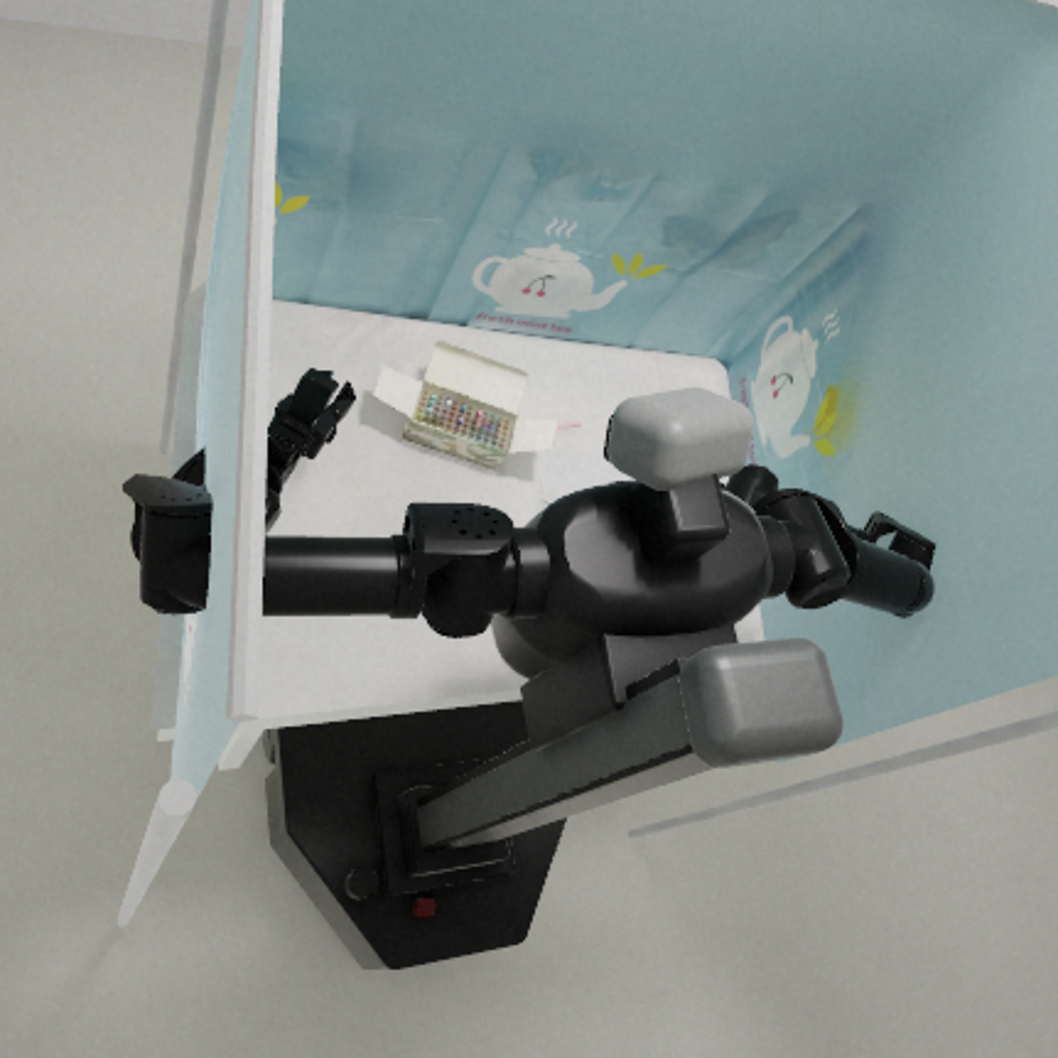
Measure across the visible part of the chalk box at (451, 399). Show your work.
Actual size ≈ 30.7 cm
Edge pixels: (380, 375), (554, 435)
Size in pixels = √((554 − 380)² + (435 − 375)²) = 184 px
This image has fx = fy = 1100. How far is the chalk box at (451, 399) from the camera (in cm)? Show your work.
Depth = focal length × actual size ÷ size in pixels = 1100 × 30.7 ÷ 184 = 183.5 cm
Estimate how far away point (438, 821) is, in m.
1.87
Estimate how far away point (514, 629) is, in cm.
132.0
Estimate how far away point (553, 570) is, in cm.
121.6
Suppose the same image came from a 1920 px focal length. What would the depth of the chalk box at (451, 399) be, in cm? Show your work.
Depth = focal length × actual size ÷ size in pixels = 1920 × 30.7 ÷ 184 = 320.3 cm
